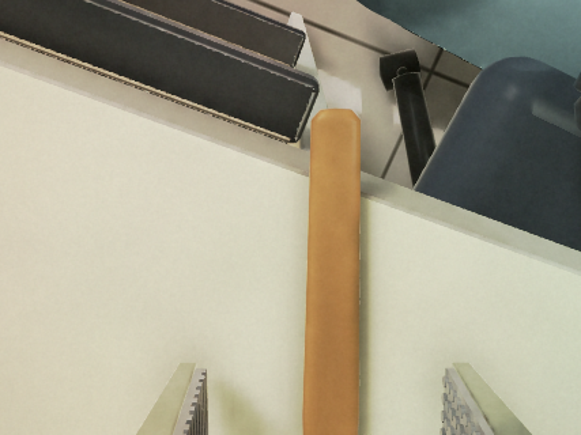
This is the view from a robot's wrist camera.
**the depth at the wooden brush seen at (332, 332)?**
172 millimeters

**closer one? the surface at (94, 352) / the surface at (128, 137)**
the surface at (128, 137)

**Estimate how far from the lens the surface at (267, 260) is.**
171 millimeters

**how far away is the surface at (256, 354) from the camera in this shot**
182 millimeters

